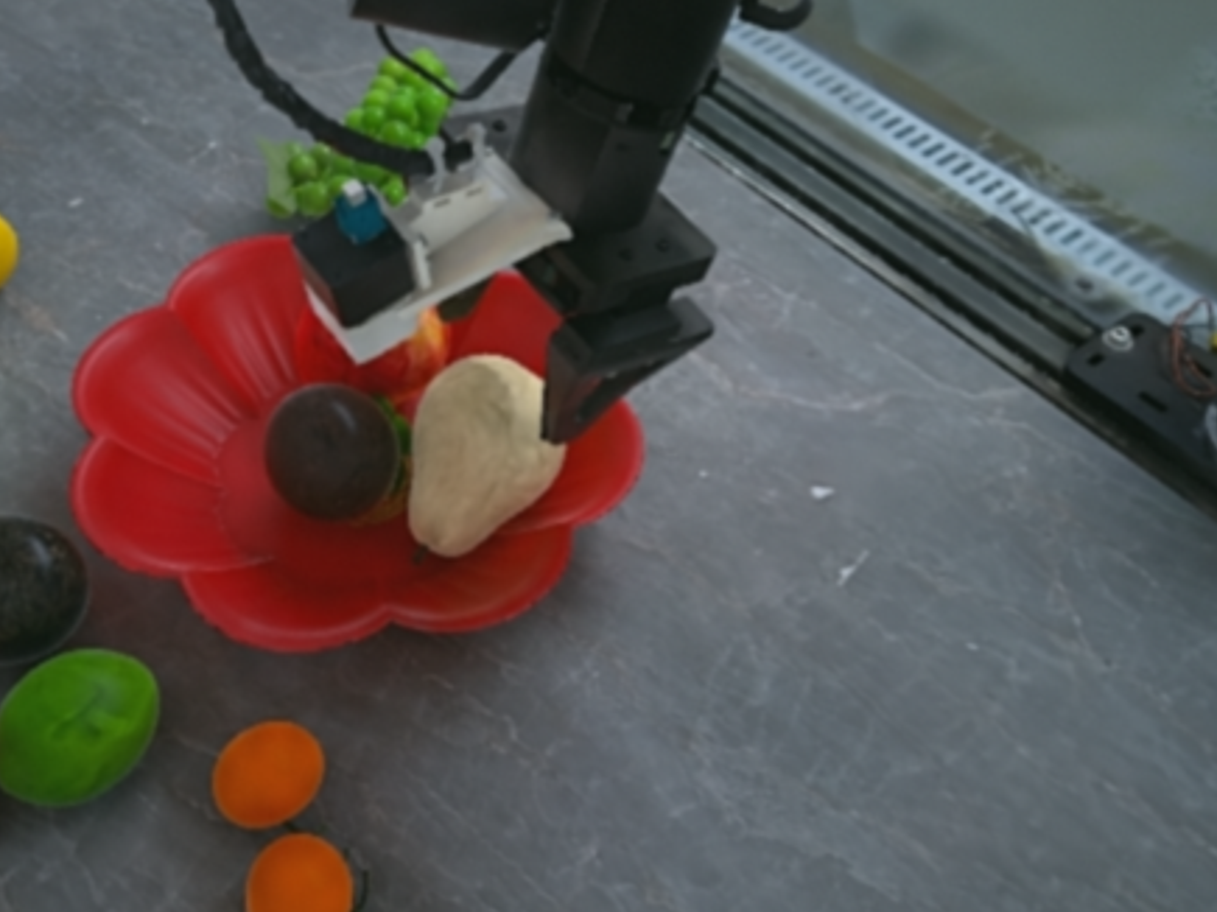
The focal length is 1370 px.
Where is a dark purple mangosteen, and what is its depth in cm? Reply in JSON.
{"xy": [314, 471], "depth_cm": 58.2}
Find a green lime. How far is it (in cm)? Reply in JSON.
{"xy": [82, 720], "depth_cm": 50.9}
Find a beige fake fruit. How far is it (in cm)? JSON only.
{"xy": [454, 443], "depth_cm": 58.4}
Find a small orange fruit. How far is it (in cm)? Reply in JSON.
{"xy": [289, 896], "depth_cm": 47.1}
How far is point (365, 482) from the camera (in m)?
0.589
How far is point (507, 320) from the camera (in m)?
0.674
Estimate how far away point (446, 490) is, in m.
0.587
